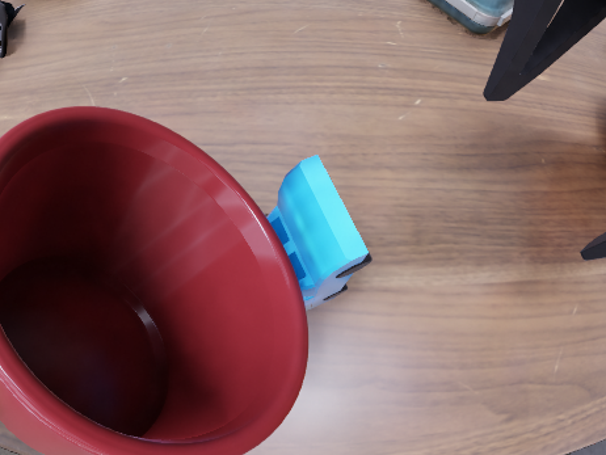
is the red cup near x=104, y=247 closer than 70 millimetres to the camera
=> no
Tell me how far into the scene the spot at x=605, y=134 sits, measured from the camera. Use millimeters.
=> around 225 millimetres
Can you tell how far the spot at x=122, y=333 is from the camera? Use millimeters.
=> around 136 millimetres
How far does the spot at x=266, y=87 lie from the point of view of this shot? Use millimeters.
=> around 223 millimetres
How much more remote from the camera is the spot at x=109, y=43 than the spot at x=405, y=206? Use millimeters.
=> around 35 millimetres
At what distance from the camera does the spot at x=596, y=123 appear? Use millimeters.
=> around 227 millimetres
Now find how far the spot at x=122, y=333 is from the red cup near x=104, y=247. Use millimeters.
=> around 35 millimetres
